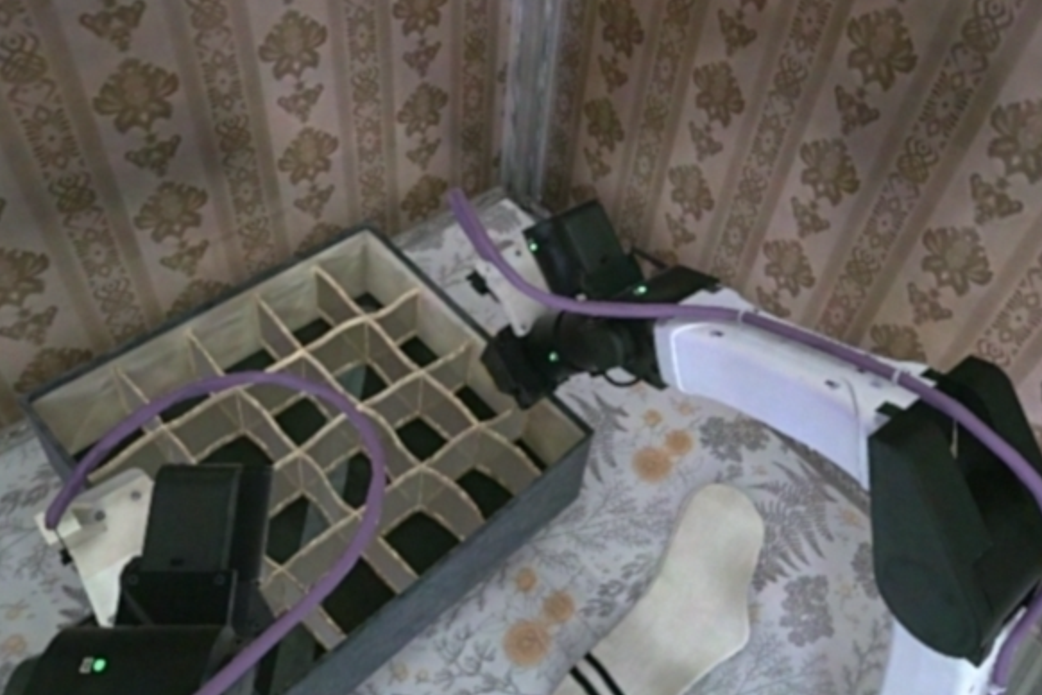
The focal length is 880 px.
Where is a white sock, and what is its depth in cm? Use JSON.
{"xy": [717, 626], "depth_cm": 79.5}
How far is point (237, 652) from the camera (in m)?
0.39
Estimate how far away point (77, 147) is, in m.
0.72
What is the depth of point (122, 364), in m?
0.72
